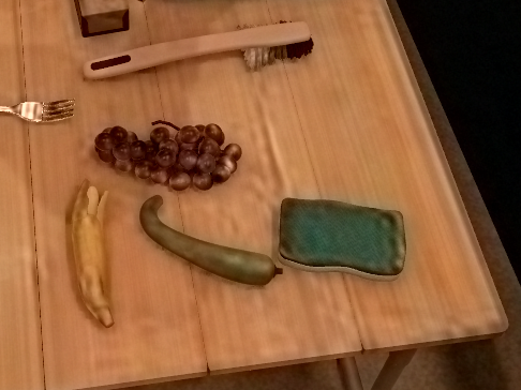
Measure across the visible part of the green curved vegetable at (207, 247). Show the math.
True size ≈ 14.8 cm
Opposite edges: (140, 210), (269, 282)
Size in pixels = √((269 − 140)² + (282 − 210)²) = 148 px
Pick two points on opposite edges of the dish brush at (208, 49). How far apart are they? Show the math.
True size ≈ 26.0 cm
Opposite edges: (86, 61), (311, 40)
Size in pixels = √((311 − 86)² + (61 − 40)²) = 226 px
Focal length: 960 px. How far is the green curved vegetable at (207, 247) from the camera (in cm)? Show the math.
Distance from the camera = focal length × true size ÷ size in pixels = 960 × 14.8 ÷ 148 = 96.0 cm
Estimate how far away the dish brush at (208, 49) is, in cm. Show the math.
Distance from the camera = focal length × true size ÷ size in pixels = 960 × 26.0 ÷ 226 = 110.4 cm
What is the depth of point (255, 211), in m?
0.999
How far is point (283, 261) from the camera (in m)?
0.956
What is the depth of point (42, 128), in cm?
106.4
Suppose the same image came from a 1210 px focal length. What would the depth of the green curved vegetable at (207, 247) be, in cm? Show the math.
Distance from the camera = focal length × true size ÷ size in pixels = 1210 × 14.8 ÷ 148 = 121.0 cm
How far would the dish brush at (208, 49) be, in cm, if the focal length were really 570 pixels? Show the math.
Distance from the camera = focal length × true size ÷ size in pixels = 570 × 26.0 ÷ 226 = 65.6 cm
